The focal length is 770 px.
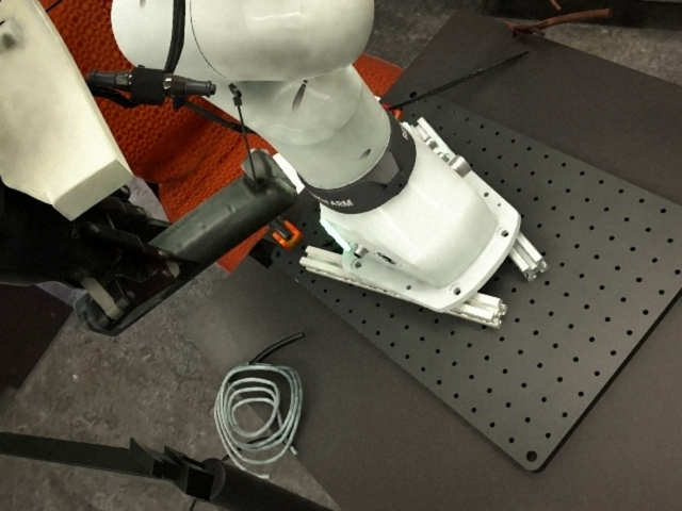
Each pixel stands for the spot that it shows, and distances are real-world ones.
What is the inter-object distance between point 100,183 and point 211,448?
1.619 m

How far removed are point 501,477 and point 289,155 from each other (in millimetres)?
376

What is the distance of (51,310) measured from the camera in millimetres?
2331

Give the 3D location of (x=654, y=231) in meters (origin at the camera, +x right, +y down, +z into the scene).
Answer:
(0.318, -0.024, 0.778)

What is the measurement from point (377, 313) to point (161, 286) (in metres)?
0.446

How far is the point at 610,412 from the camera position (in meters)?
0.729

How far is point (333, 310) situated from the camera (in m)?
0.944

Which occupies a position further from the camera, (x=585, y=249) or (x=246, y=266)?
(x=246, y=266)

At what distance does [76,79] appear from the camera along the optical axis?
370 millimetres

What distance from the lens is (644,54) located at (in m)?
1.822

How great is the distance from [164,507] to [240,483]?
1493mm

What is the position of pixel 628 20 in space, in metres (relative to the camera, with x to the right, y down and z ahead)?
(0.707, -0.578, 1.892)

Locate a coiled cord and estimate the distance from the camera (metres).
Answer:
[296, 386], 0.888 metres

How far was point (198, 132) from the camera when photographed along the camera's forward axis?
1.572 m

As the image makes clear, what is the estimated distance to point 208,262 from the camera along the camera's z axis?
1.799 feet

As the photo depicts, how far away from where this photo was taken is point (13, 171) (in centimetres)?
37.5

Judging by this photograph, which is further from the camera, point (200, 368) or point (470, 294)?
point (200, 368)

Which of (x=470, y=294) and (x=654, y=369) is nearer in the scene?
(x=654, y=369)
